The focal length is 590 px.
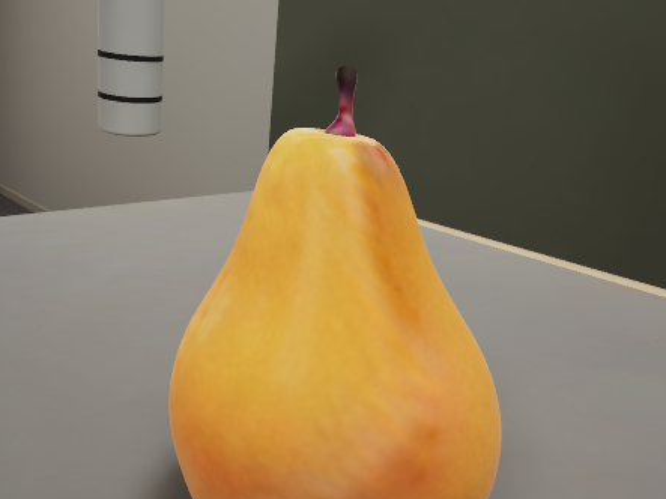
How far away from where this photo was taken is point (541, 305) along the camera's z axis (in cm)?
29.6

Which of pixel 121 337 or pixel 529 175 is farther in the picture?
pixel 529 175

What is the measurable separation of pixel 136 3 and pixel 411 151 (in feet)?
1.470

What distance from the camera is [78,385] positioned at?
7.18 inches

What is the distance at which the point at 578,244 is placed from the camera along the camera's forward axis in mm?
711

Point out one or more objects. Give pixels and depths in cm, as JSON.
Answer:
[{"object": "yellow-orange pear", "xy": [331, 355], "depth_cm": 10.2}]

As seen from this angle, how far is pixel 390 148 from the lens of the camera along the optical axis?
0.854 m

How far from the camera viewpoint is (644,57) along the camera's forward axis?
2.090ft

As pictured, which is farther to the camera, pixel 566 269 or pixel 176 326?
pixel 566 269

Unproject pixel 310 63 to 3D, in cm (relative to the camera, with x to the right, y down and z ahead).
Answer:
(-3.6, -29.0, 92.2)

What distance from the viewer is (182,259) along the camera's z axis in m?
0.306

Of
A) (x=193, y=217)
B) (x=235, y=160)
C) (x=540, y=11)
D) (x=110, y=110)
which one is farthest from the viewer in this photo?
(x=235, y=160)

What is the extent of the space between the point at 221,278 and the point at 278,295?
18 millimetres

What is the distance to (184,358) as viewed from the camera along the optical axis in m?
0.116

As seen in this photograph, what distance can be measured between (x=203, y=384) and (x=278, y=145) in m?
0.049

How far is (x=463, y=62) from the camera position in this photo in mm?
762

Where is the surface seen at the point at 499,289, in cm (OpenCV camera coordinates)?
(8.5, 2.0, 31.3)

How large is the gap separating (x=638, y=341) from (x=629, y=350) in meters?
0.014
